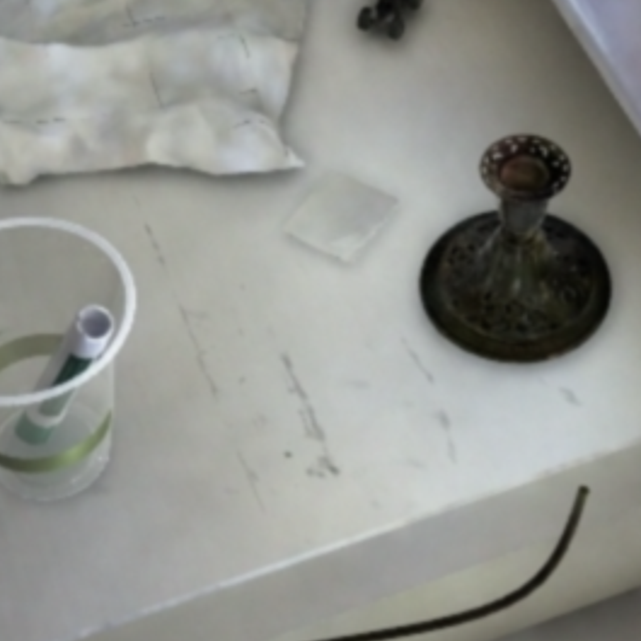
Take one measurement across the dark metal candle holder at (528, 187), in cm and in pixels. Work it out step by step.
Real span ≈ 8.7 cm
Edge pixels: (462, 220), (609, 303)
Span in pixels = √((609 - 462)² + (303 - 220)²) = 169 px
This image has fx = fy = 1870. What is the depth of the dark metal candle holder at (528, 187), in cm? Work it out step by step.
Depth = focal length · real span / span in pixels = 1870 · 8.7 / 169 = 96.3 cm
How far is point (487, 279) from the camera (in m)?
0.898
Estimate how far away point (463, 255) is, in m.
0.920
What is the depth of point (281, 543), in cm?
82.2
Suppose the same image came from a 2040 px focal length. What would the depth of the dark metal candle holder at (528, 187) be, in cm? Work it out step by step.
Depth = focal length · real span / span in pixels = 2040 · 8.7 / 169 = 105.0 cm
